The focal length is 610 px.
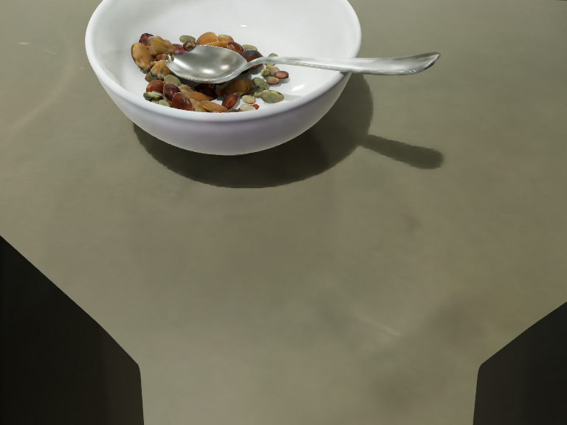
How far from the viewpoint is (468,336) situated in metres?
0.310

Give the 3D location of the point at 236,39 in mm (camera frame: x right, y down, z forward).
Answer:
(-33, -122, 428)

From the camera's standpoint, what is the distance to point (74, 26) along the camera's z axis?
0.483 m

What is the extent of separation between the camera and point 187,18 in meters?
0.423

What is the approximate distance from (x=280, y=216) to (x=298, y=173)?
3.8cm

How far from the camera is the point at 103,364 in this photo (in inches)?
2.47

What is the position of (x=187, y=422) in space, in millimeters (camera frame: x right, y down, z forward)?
(-44, 97, 279)

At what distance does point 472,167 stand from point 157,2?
0.235m

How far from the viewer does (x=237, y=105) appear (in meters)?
0.393

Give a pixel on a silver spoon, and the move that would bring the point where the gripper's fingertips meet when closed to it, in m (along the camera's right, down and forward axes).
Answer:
(201, 59), offset (-0.058, -0.128, 0.329)

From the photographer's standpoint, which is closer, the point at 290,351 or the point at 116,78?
the point at 290,351

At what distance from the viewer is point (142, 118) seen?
0.326m

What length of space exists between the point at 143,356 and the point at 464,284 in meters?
0.174

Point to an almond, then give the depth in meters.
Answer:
(244, 85), 0.395 meters

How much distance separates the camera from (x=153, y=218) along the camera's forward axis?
357mm

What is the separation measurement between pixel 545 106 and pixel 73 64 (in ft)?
1.129

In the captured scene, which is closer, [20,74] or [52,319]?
[52,319]

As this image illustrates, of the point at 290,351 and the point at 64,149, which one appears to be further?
the point at 64,149

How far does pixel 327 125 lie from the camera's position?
1.351ft
